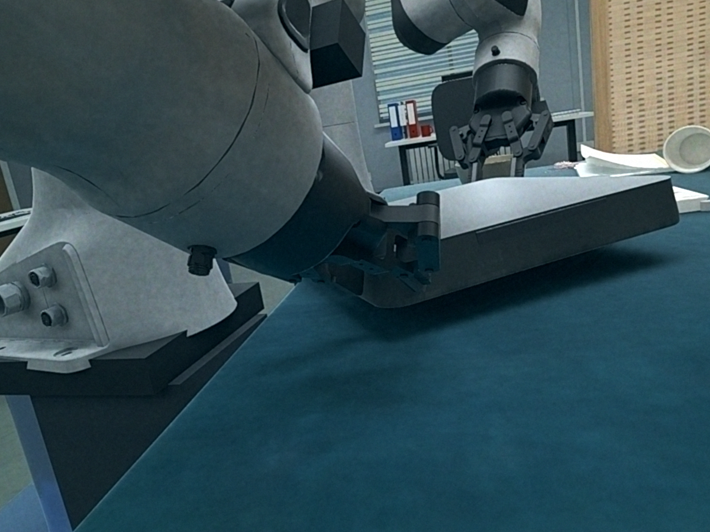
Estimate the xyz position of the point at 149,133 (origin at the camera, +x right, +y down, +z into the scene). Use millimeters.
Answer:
(-61, -39, 165)

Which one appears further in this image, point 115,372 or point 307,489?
point 115,372

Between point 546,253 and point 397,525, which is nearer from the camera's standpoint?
point 397,525

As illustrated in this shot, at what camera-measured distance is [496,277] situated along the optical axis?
0.410m

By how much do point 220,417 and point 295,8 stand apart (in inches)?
8.80

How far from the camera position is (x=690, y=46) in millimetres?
1201

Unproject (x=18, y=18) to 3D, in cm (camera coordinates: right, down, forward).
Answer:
(-7.5, -5.6, 12.4)

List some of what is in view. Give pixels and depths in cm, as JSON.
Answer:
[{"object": "white book", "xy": [602, 162], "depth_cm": 107.4}, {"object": "white paper cup", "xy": [690, 142], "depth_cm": 94.8}]

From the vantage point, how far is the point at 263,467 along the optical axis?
26.9cm

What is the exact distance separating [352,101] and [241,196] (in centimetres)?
71.1

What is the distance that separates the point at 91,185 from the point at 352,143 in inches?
27.95

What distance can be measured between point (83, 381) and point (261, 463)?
0.618 feet

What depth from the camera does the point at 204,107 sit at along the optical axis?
0.565 ft

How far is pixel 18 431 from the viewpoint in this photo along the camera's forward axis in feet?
2.380

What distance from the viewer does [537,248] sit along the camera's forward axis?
0.420m

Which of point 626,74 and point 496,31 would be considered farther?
point 626,74

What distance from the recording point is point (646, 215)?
1.477 feet

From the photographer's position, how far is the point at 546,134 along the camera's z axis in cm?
70.8
